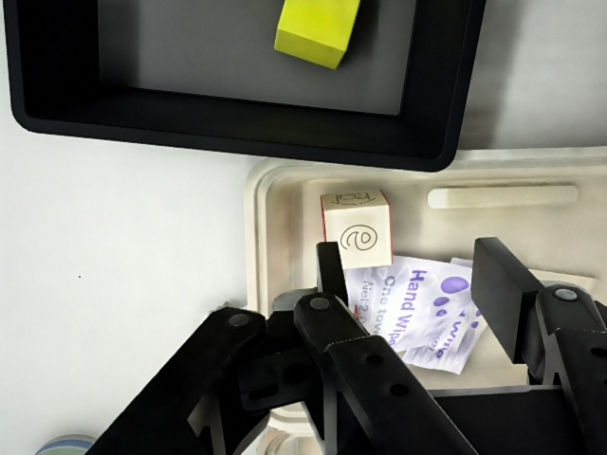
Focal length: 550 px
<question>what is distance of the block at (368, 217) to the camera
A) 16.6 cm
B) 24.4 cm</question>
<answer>B</answer>
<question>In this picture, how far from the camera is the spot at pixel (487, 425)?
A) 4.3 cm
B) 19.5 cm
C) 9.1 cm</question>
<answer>C</answer>
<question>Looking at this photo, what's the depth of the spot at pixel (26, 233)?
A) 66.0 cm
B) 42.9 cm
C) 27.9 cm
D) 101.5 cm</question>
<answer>C</answer>
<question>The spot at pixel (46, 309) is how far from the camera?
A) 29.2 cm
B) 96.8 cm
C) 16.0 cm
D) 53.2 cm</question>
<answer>A</answer>
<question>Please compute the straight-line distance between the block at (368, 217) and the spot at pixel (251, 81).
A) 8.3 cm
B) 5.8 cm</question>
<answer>A</answer>
